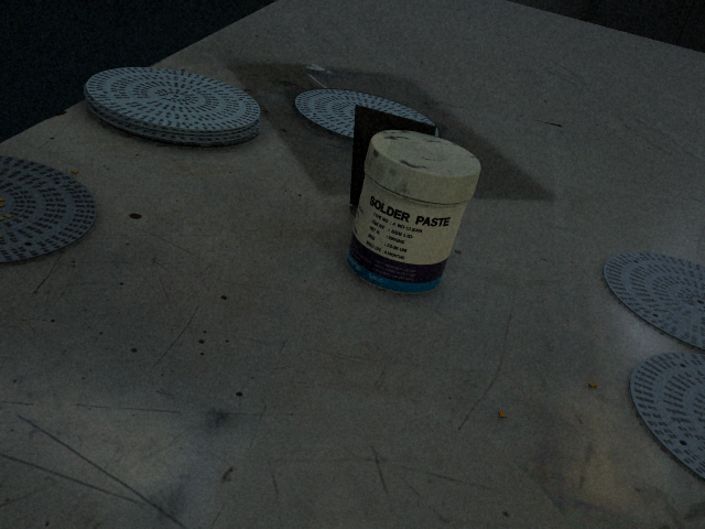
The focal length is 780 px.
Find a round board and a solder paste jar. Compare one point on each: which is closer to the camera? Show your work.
Round board: pixel (681, 295), depth ≈ 51.0 cm
Solder paste jar: pixel (399, 252), depth ≈ 42.1 cm
Depths: 42.1 < 51.0
Answer: solder paste jar
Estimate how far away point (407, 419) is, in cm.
34.3
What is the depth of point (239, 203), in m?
0.491
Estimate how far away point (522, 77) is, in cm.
96.3
